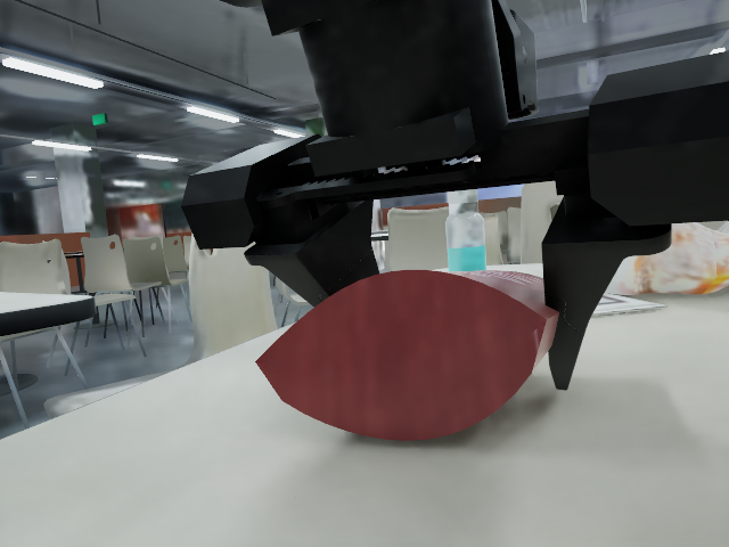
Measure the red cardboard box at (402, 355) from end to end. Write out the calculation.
Actual span: about 8.5 cm
Opposite edges: (261, 355), (544, 355)
Span in the image = 544 - 261 = 283 px
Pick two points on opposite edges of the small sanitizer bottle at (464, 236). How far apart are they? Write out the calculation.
Actual span: about 3.7 cm
Opposite edges: (446, 238), (485, 235)
Span in the image = sqrt((485 - 446)^2 + (238 - 235)^2) = 39 px
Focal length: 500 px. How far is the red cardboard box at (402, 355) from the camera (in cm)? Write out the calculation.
Depth = focal length * actual span / span in the image = 500 * 8.5 / 283 = 15.0 cm
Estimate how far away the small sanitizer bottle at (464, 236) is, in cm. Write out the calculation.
Depth = focal length * actual span / span in the image = 500 * 3.7 / 39 = 47.4 cm
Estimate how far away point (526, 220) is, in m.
0.82
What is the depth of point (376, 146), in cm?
14.1
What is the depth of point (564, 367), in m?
0.17
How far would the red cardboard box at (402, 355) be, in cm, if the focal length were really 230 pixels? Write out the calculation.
Depth = focal length * actual span / span in the image = 230 * 8.5 / 283 = 6.9 cm
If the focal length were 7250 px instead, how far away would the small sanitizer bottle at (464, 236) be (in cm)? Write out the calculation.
Depth = focal length * actual span / span in the image = 7250 * 3.7 / 39 = 687.8 cm
